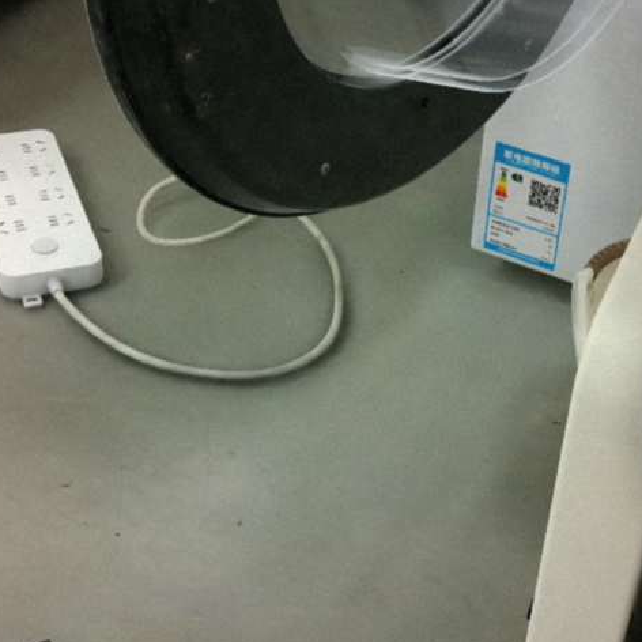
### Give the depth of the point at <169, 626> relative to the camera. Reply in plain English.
1.02 meters, roughly.

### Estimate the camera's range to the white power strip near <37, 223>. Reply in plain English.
Depth: 1.34 meters.

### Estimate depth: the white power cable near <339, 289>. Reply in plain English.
Looks like 1.31 meters.

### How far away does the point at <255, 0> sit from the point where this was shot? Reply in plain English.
Estimated at 0.81 meters.

